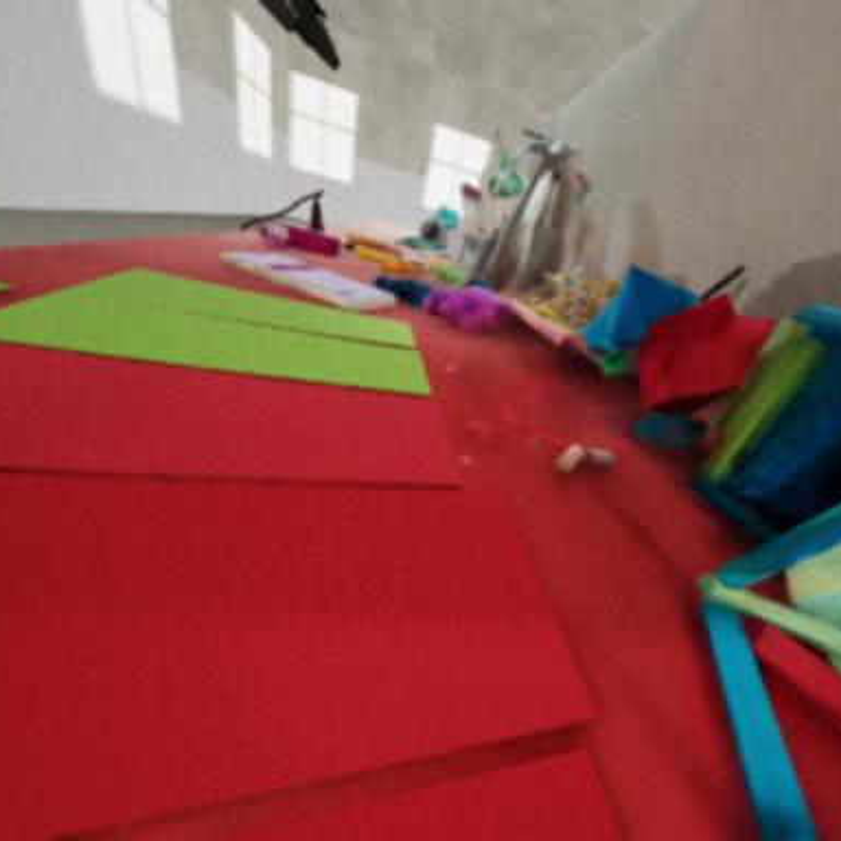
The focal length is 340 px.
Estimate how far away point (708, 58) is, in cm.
40.8
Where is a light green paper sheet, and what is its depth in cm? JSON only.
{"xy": [136, 327], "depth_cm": 18.1}
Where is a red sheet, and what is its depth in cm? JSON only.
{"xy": [382, 439], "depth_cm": 15.1}
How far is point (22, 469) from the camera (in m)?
0.096
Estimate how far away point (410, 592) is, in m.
0.092
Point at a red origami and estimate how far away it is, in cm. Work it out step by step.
Pixel: (671, 351)
Edges: (648, 328), (742, 381)
Size in pixels = √((742 − 648)² + (381 − 328)²) = 108 px
Real size ≈ 7.5 cm
Distance = focal length × real size ÷ size in pixels = 340 × 7.5 ÷ 108 = 23.6 cm
